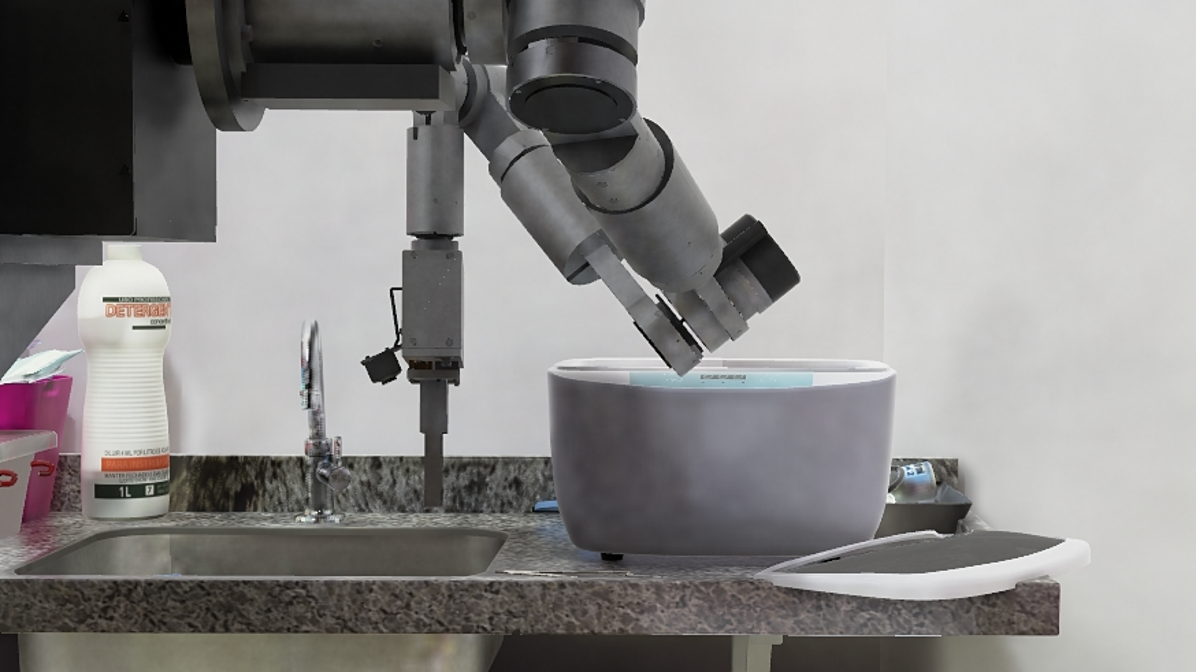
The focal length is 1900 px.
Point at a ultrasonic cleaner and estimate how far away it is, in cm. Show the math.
Location: (754, 468)
Edges: (551, 459), (891, 459)
Apparent span = 891 - 551 = 340 px
True span: about 27.6 cm
Depth = focal length * true span / apparent span = 1900 * 27.6 / 340 = 154.2 cm
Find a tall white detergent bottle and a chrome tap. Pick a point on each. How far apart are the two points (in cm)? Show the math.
Tall white detergent bottle: at (115, 392), depth: about 179.3 cm
Chrome tap: at (318, 490), depth: about 180.6 cm
Offset in the image plane: about 21.0 cm
Depth offset = 180.6 - 179.3 = 1.3 cm
Total distance = sqrt(offset in the image plane^2 + depth offset^2) = sqrt(21.0^2 + 1.3^2) = 21.0 cm
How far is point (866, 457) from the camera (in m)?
1.533
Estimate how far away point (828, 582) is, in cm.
132.7
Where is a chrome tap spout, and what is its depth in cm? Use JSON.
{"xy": [314, 393], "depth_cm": 169.8}
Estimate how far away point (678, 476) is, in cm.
151.5
